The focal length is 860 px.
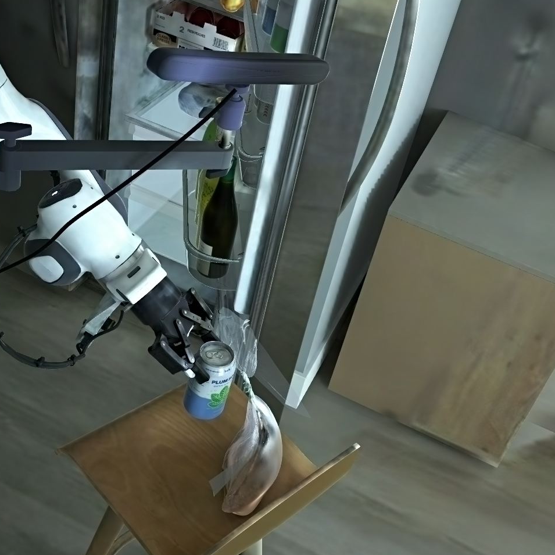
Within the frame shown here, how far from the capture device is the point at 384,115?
1509mm

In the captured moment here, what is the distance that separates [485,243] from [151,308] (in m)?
1.077

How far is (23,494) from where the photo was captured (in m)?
2.060

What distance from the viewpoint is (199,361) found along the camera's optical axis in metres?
1.283

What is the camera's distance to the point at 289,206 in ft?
5.230

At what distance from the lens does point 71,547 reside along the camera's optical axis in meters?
1.980

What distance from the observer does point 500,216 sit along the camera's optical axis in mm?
2158

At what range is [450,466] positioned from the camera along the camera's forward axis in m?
2.388

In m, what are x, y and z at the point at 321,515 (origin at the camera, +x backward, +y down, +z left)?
(-2.182, 0.602, -0.110)

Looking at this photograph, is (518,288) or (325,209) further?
(518,288)

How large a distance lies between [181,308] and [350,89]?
481mm

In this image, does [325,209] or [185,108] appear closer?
[325,209]

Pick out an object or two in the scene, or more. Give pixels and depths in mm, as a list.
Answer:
- drink can [222, 365]: 1282 mm
- plastic bag [251, 445]: 1432 mm

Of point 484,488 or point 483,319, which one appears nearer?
point 483,319

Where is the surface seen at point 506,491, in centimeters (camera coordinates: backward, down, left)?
(-235.9, 58.7, -62.6)

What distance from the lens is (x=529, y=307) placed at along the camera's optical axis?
2.083 metres

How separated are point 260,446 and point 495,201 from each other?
108.5 cm

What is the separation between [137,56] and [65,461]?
1063 millimetres
